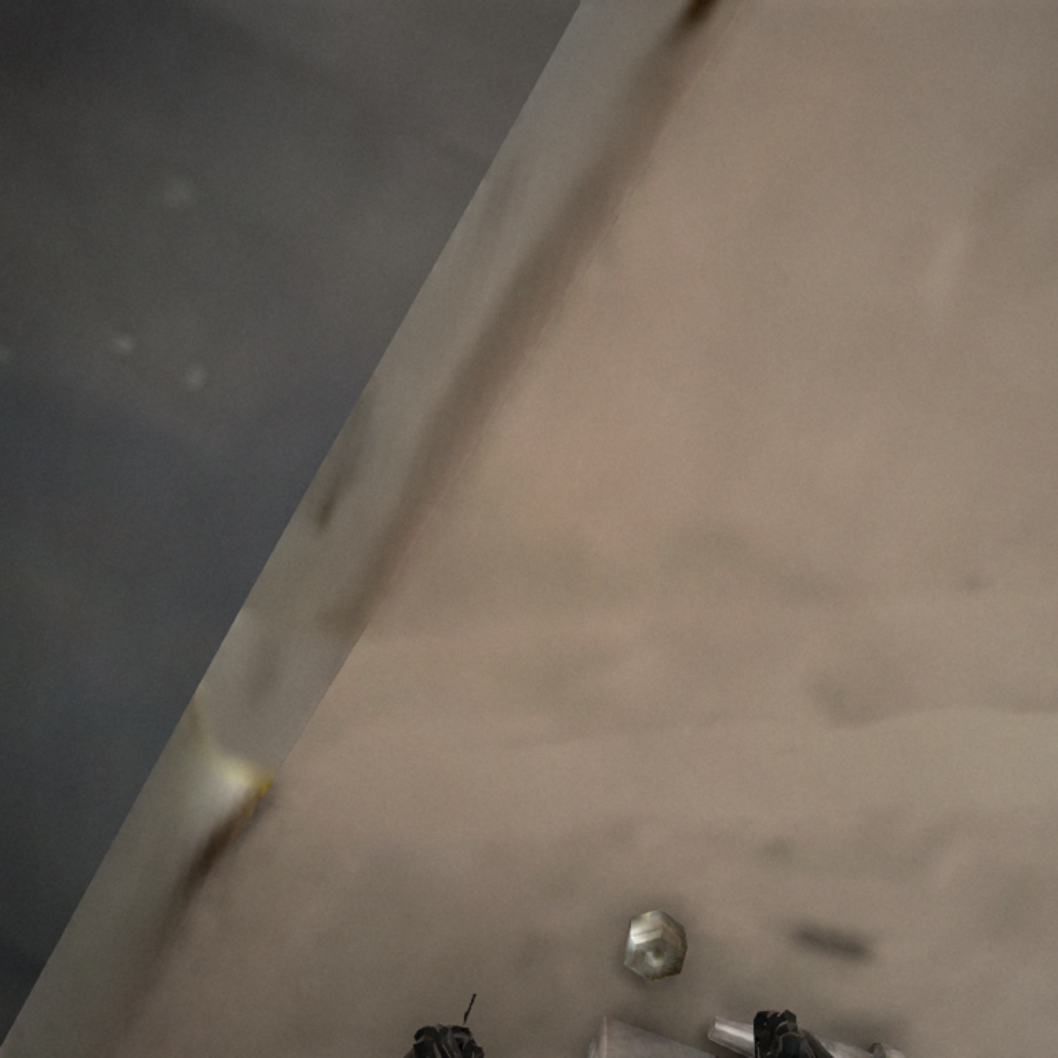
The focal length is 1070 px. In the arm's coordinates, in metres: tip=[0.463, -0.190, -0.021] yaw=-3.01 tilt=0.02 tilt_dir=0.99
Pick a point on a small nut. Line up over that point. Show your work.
Small nut: pixel (656, 941)
Going straight down, the gripper lands at: (615, 874)
Offset right in the image ~ 0.004 m
Offset up in the image ~ -0.006 m
Image right, in the arm's axes = (cos(yaw), sin(yaw)) = (cos(-3.01), sin(-3.01)) = (-0.991, -0.131)
Image up, in the arm's axes = (-sin(yaw), cos(yaw)) = (0.131, -0.991)
Move = offset right * image right + offset up * image up = 0.004 * (-0.991, -0.131) + (-0.006) * (0.131, -0.991) = (-0.005, 0.005) m
Target = tip + move = (0.463, -0.190) + (-0.005, 0.005) = (0.458, -0.185) m
Distance to move = sqrt((-0.005)**2 + 0.005**2) = 0.007 m
Lined up to begin with (within 0.02 m)? 0.007 < 0.02, so yes
